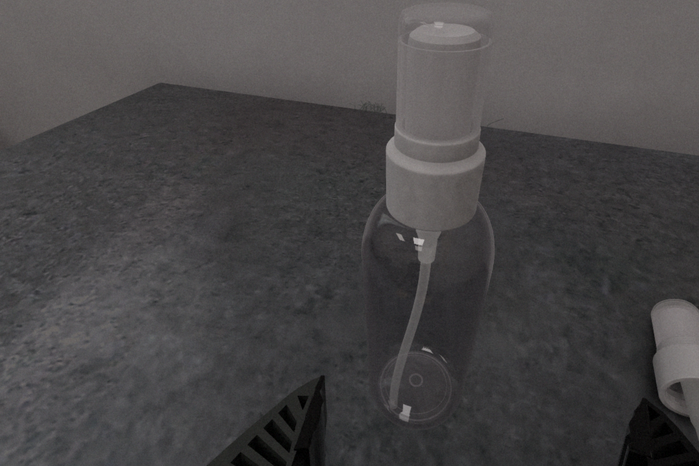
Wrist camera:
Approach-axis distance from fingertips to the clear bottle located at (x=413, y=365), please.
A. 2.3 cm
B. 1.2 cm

A. 2.3 cm

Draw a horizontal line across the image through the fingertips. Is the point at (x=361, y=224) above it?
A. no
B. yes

B. yes

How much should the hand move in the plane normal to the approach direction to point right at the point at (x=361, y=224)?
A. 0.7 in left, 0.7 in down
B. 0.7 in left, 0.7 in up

A. 0.7 in left, 0.7 in down

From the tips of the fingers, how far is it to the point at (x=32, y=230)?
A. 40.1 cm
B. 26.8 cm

B. 26.8 cm

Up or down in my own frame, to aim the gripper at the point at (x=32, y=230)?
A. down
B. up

A. down

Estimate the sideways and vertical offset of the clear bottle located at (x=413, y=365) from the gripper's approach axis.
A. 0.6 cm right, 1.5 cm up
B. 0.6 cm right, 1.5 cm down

B. 0.6 cm right, 1.5 cm down

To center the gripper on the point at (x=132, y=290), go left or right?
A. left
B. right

A. left

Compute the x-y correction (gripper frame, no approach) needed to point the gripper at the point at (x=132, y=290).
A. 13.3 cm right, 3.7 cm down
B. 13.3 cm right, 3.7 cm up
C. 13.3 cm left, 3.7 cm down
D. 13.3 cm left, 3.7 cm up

C. 13.3 cm left, 3.7 cm down

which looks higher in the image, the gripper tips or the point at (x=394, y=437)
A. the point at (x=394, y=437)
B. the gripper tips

B. the gripper tips

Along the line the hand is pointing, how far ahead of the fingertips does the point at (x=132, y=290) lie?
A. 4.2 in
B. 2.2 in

A. 4.2 in

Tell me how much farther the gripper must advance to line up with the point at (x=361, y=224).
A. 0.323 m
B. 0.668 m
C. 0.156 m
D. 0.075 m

C. 0.156 m

